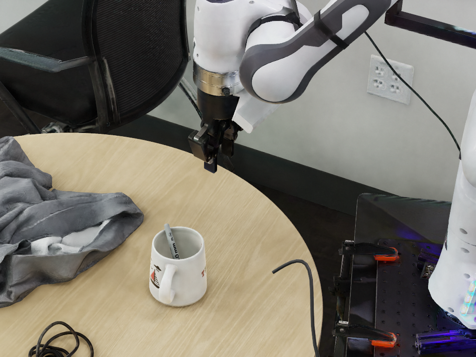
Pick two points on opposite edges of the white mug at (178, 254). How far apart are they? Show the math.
Real size ≈ 13.6 cm
Edge pixels: (178, 226), (178, 306)
Size in the image = 306 - 226 = 80 px
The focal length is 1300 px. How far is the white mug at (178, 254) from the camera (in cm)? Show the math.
Depth = focal length × real size / size in the image = 1300 × 13.6 / 80 = 221.0 cm
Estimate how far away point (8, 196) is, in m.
2.294
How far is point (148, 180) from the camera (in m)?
2.481
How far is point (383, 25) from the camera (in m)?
3.228
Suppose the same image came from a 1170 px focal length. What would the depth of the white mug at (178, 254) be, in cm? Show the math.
Depth = focal length × real size / size in the image = 1170 × 13.6 / 80 = 198.9 cm
